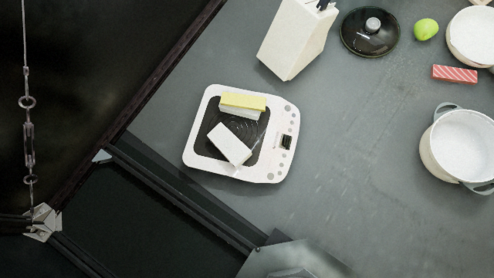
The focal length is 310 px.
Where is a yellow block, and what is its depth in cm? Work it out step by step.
Location: (252, 103)
Edge pixels: (220, 98), (265, 104)
Size in pixels = √((265 - 220)² + (104 - 98)²) = 45 px
Physical size ≈ 7.5 cm
Depth = focal length · physical size / size in pixels = 310 · 7.5 / 45 = 51.7 cm
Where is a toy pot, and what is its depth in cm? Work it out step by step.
Location: (455, 150)
Edge pixels: (449, 182), (479, 112)
Size in pixels = √((479 - 449)² + (182 - 112)²) = 76 px
Physical size ≈ 12.0 cm
Depth = focal length · physical size / size in pixels = 310 · 12.0 / 76 = 48.9 cm
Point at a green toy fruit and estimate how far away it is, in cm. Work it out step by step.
Location: (421, 32)
Edge pixels: (426, 18), (426, 39)
Size in pixels = 39 - 18 = 21 px
Physical size ≈ 3.7 cm
Depth = focal length · physical size / size in pixels = 310 · 3.7 / 21 = 54.6 cm
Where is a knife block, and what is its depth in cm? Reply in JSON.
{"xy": [293, 43], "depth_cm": 51.4}
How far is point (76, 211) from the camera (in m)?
0.544
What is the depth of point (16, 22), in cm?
33.6
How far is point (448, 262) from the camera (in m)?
0.482
